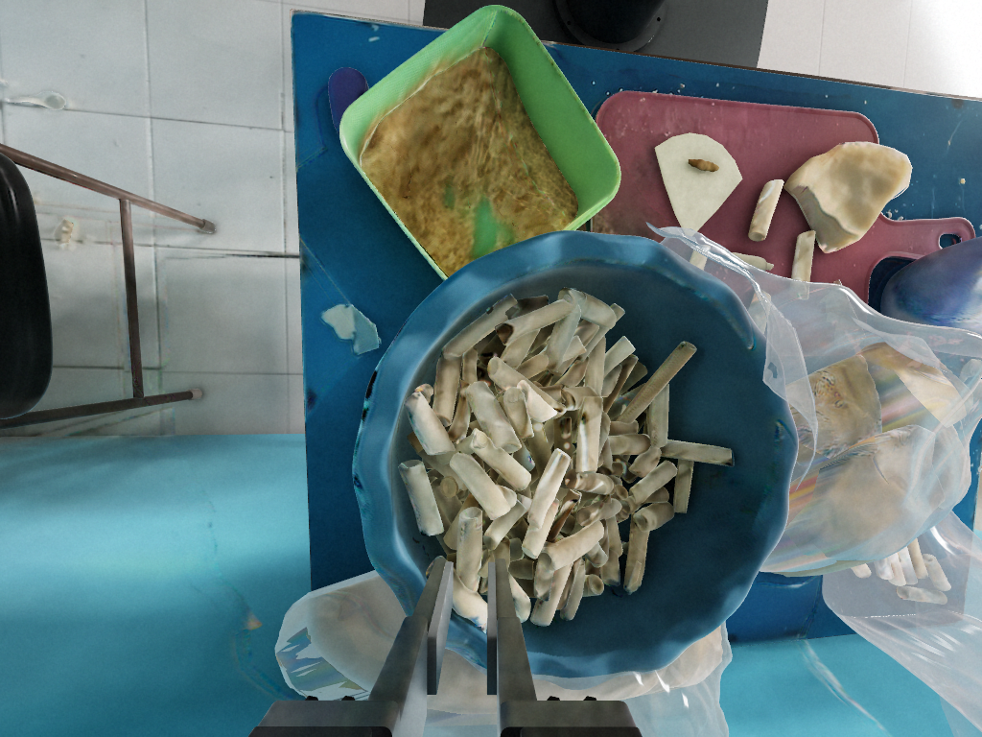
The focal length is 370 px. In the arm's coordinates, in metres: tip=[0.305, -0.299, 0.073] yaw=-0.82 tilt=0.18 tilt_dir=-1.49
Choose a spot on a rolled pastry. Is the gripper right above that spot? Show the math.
Rolled pastry: pixel (474, 523)
Spot straight below the gripper: (466, 548)
Offset right in the picture ≈ 0.004 m
Offset up in the picture ≈ 0.015 m
Picture right, in the arm's axes = (cos(yaw), sin(yaw)) = (cos(-0.82), sin(-0.82)) = (0.682, -0.731)
Picture up, in the arm's axes = (-sin(yaw), cos(yaw)) = (0.731, 0.682)
Move = offset right × picture right + offset up × picture up = 0.004 × (0.682, -0.731) + 0.015 × (0.731, 0.682) = (0.014, 0.007) m
Target = tip + move = (0.305, -0.299) + (0.014, 0.007) = (0.319, -0.292) m
Length of the move = √(0.014² + 0.007²) = 0.016 m
Lined up (within 0.02 m)? 0.016 < 0.02, so yes
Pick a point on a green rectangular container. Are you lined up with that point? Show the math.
Green rectangular container: pixel (554, 98)
Spot straight below the gripper: (466, 548)
Offset right in the picture ≈ 0.059 m
Offset up in the picture ≈ 0.247 m
Picture right, in the arm's axes = (cos(yaw), sin(yaw)) = (cos(-0.82), sin(-0.82)) = (0.682, -0.731)
Picture up, in the arm's axes = (-sin(yaw), cos(yaw)) = (0.731, 0.682)
Move = offset right × picture right + offset up × picture up = 0.059 × (0.682, -0.731) + 0.247 × (0.731, 0.682) = (0.221, 0.125) m
Target = tip + move = (0.305, -0.299) + (0.221, 0.125) = (0.526, -0.174) m
Length of the move = √(0.221² + 0.125²) = 0.254 m
Lined up (within 0.02 m)? 0.254 ≥ 0.02, so no
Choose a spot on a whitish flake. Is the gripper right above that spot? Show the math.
Whitish flake: pixel (366, 339)
Spot straight below the gripper: (466, 548)
Offset right in the picture ≈ -0.062 m
Offset up in the picture ≈ 0.105 m
Picture right, in the arm's axes = (cos(yaw), sin(yaw)) = (cos(-0.82), sin(-0.82)) = (0.682, -0.731)
Picture up, in the arm's axes = (-sin(yaw), cos(yaw)) = (0.731, 0.682)
Move = offset right × picture right + offset up × picture up = -0.062 × (0.682, -0.731) + 0.105 × (0.731, 0.682) = (0.034, 0.117) m
Target = tip + move = (0.305, -0.299) + (0.034, 0.117) = (0.339, -0.182) m
Length of the move = √(0.034² + 0.117²) = 0.122 m
Lined up (within 0.02 m)? 0.122 ≥ 0.02, so no
